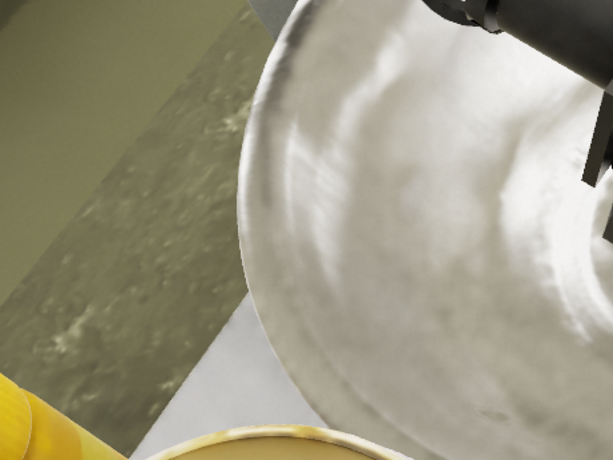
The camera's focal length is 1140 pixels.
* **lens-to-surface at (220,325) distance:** 1.8 meters.
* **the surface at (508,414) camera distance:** 0.5 meters.
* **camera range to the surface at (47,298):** 1.9 meters.
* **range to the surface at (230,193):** 1.9 meters.
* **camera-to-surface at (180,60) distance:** 2.1 meters.
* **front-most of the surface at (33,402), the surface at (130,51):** The surface at (33,402).
